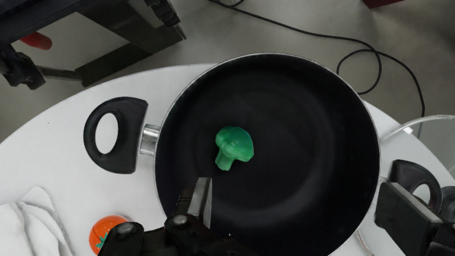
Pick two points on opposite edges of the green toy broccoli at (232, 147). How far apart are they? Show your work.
Physical size ≈ 4.3 cm
Opposite edges: (219, 147), (253, 148)
Size in pixels = sqrt((253 - 219)^2 + (148 - 147)^2) = 34 px
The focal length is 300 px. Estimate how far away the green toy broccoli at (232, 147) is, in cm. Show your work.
Depth = focal length * physical size / size in pixels = 300 * 4.3 / 34 = 37.9 cm
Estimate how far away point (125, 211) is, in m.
0.425
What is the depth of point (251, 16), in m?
1.123
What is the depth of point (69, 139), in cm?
40.9
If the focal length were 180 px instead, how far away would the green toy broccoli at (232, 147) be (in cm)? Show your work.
Depth = focal length * physical size / size in pixels = 180 * 4.3 / 34 = 22.8 cm
